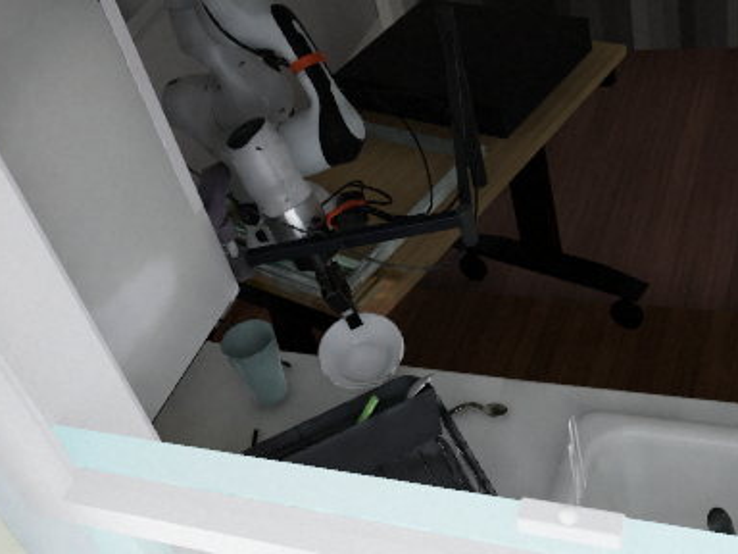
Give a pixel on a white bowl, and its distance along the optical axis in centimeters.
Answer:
(360,356), 163.0 centimeters

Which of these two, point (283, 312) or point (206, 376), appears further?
point (283, 312)

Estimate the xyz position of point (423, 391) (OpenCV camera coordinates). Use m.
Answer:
(0.077, 0.161, 1.448)

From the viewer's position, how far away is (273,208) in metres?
1.521

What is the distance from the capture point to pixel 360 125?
5.121ft

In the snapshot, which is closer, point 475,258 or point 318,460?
point 318,460

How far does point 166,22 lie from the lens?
3.069 m

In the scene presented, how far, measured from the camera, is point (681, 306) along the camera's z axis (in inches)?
115.99

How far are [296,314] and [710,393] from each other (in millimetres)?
1230

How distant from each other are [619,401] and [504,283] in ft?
5.503

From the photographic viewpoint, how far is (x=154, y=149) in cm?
102.5

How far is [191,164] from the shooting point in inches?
127.18

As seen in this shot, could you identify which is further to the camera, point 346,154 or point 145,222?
point 346,154

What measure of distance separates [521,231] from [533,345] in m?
0.330

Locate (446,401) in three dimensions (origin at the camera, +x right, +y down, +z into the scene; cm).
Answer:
(12.2, 19.5, 161.6)

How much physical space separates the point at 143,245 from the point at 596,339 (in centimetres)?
211.1

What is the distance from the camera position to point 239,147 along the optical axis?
1.493 m

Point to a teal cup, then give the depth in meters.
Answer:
(260, 345), 1.702 meters

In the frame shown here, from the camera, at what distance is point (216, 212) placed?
1382 mm
